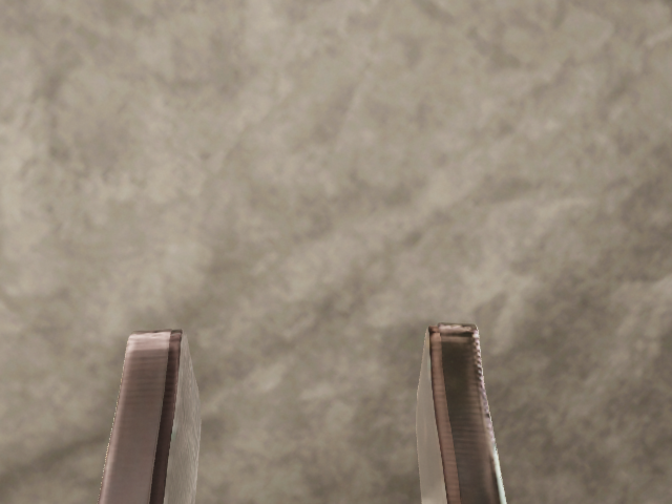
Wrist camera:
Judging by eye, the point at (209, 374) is 20.5cm from the camera.
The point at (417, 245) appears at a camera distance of 20.6cm.
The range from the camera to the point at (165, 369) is 9.9cm.
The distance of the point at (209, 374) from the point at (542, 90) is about 11.1cm.
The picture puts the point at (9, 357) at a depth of 19.8cm.
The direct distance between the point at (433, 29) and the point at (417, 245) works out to 5.4cm.
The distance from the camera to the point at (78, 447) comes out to 20.2cm.
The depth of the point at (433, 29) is 19.7cm.
